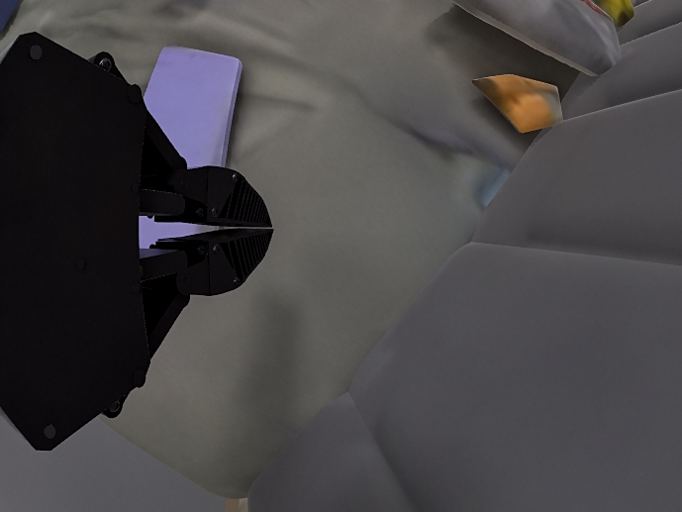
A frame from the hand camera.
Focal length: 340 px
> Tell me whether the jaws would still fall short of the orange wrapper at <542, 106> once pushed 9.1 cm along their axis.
Yep
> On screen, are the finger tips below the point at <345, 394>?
Nope
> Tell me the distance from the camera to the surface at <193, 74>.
19.3 cm
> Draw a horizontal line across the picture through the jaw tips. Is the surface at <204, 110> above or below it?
Above
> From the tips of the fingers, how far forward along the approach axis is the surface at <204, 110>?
1.7 cm
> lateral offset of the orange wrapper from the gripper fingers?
Right 20.5 cm
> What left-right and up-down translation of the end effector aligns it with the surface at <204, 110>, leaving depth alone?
Left 5.0 cm; up 8.1 cm
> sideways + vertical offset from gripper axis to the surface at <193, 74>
Left 6.1 cm; up 10.9 cm
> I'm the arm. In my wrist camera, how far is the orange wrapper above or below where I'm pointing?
Up 11.0 cm
